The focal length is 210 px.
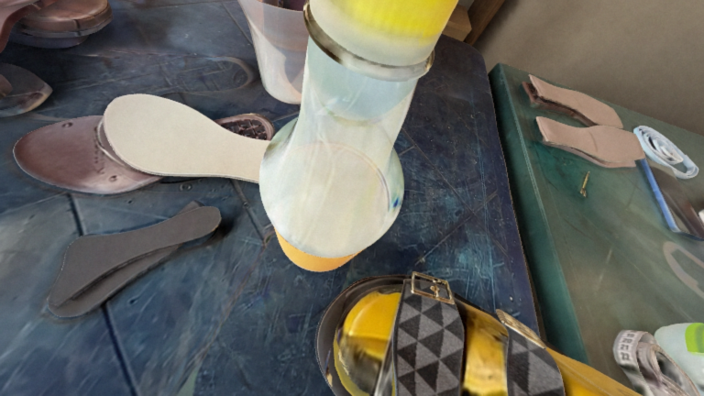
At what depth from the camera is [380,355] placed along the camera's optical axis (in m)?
0.15

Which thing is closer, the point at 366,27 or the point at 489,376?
the point at 366,27

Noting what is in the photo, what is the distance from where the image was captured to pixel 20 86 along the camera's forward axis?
221mm

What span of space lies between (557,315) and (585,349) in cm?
4.0

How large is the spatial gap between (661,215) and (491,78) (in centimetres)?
43.6

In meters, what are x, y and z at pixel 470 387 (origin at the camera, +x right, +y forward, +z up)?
(0.077, 0.139, -0.123)

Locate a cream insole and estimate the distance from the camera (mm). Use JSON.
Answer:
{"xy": [155, 120], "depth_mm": 236}

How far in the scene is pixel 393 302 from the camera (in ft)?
0.57

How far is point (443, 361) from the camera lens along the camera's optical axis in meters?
0.15

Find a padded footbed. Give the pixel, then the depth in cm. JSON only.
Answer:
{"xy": [588, 139], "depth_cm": 43.2}

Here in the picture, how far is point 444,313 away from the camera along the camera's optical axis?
0.16 meters

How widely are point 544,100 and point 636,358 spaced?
1.542 ft

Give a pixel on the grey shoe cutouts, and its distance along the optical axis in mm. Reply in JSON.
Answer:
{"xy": [113, 248], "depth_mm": 189}

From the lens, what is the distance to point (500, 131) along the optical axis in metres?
0.46

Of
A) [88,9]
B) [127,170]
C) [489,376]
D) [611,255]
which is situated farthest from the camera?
[611,255]

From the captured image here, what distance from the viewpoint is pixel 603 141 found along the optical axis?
444 millimetres

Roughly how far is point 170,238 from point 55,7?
30.2cm

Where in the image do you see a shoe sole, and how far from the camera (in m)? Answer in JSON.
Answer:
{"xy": [94, 165], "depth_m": 0.213}

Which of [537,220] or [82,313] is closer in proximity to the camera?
[82,313]

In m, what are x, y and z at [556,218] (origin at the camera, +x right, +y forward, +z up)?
(0.335, 0.350, -0.034)

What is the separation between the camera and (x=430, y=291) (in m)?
0.18

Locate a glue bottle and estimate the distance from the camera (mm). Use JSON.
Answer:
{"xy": [308, 168], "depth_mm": 89}
